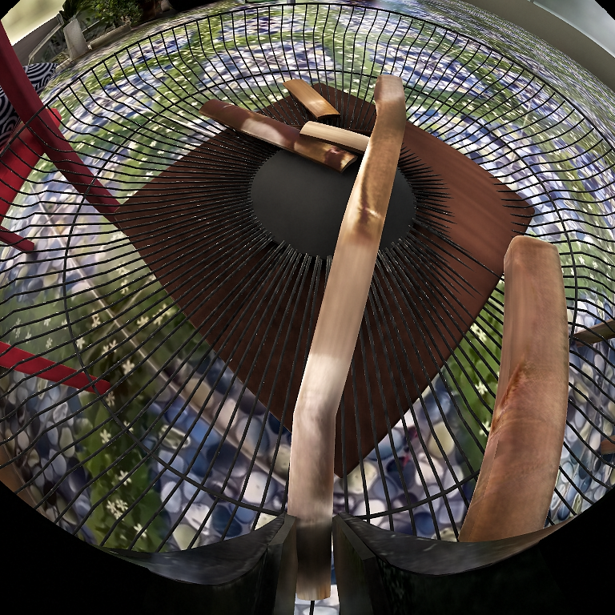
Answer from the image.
Question: Give the 3D distance separating the split firewood strip at (313, 580) and the point at (58, 476).
Answer: 51.8 cm

Question: How much distance separates the camera from the stool at (469, 208)?
Answer: 15.9 cm

Question: Which is nearer to the camera, would you say: the wooden offcut at (537, 308) or the point at (27, 444)?
Answer: The wooden offcut at (537, 308)

Question: Compute the depth of the black wire basket at (304, 194) in camera coordinates.
Answer: 15.8 cm

Question: how far away is the split firewood strip at (313, 580) from the camera in this shot
Answer: 6.7 cm

Question: For the point at (469, 498) and the point at (243, 347), which is farther from the camera?
Answer: The point at (469, 498)

Question: So how far away from us is the point at (306, 311) in this picture?
Answer: 13.2 cm

Question: Range to the point at (58, 476)?
Answer: 29.8 cm

